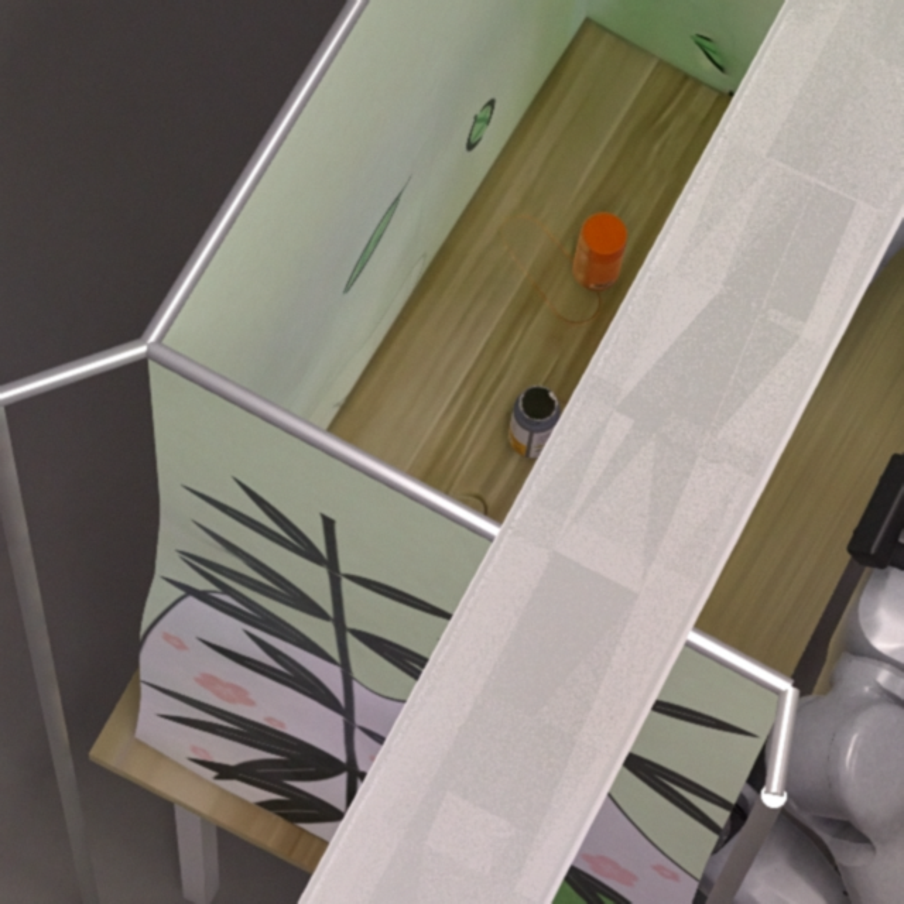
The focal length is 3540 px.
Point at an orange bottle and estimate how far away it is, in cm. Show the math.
Location: (595, 270)
Edge pixels: (573, 262), (619, 269)
Apparent size = sqrt((619 - 573)^2 + (269 - 262)^2) = 47 px
True size ≈ 5.3 cm
Distance from the camera = focal length * true size / apparent size = 3540 * 5.3 / 47 = 399.2 cm
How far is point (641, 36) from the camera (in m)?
4.077
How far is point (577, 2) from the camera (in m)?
4.011
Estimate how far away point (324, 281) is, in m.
3.357
